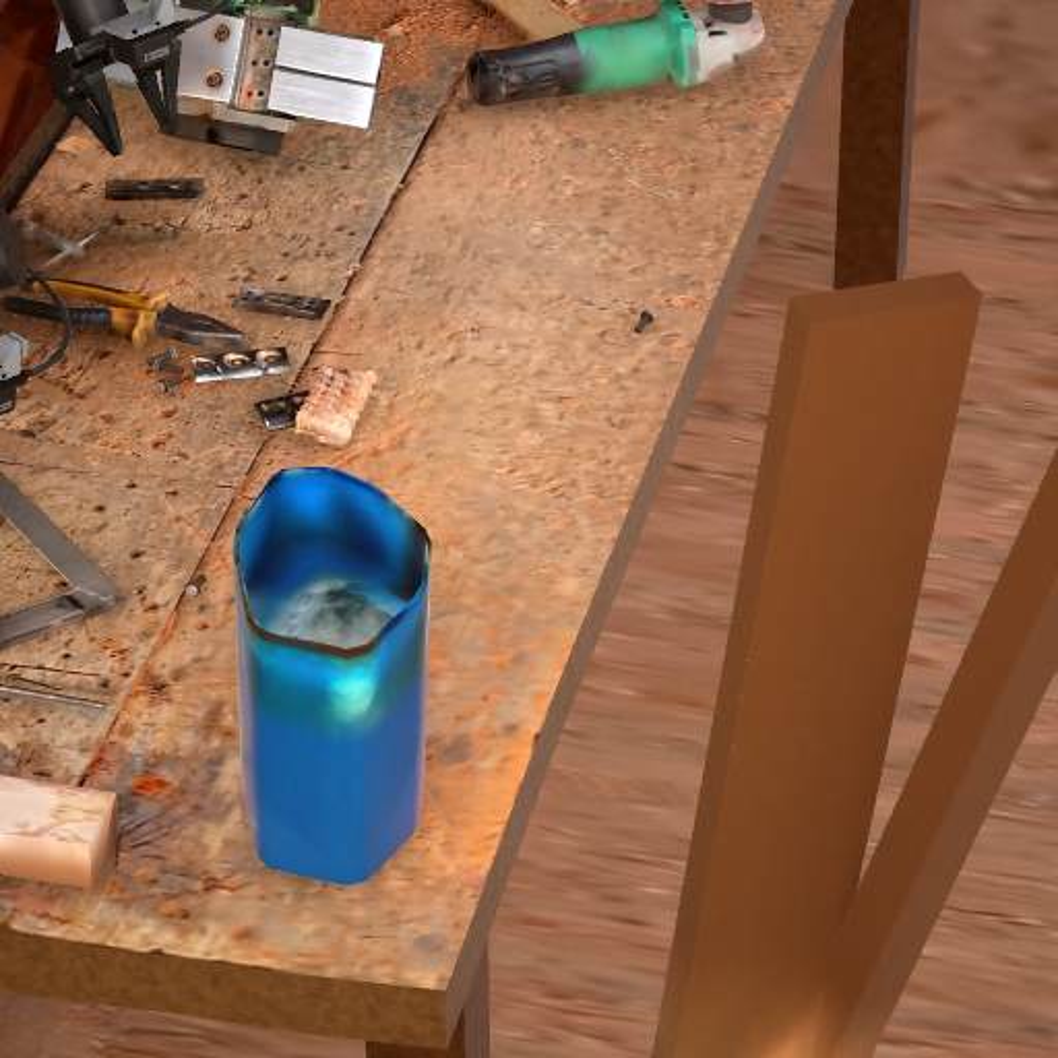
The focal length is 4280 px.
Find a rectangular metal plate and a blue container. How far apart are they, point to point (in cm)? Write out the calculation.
Rectangular metal plate: pixel (253, 296), depth ≈ 387.8 cm
Blue container: pixel (306, 604), depth ≈ 320.3 cm
Difference across the image ≈ 28.0 cm
Depth difference = 387.8 − 320.3 = 67.5 cm
Distance = √(difference across the image² + depth difference²) = √(28.0² + 67.5²) = 73.1 cm
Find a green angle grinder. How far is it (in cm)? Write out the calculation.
Position in the image: (689, 50)
Opposite edges: (467, 63), (764, 37)
Size in the image = √((764 − 467)² + (63 − 37)²) = 298 px
True size ≈ 29.2 cm
Depth = focal length × true size / size in the image = 4280 × 29.2 / 298 = 419.4 cm
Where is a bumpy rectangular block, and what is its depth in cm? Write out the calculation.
Position in the image: (346, 391)
Opposite edges: (310, 393), (359, 415)
Size in the image = √((359 − 310)² + (415 − 393)²) = 54 px
True size ≈ 4.7 cm
Depth = focal length × true size / size in the image = 4280 × 4.7 / 54 = 372.5 cm
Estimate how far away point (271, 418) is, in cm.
371.4
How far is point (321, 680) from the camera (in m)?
3.081
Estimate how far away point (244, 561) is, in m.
3.202
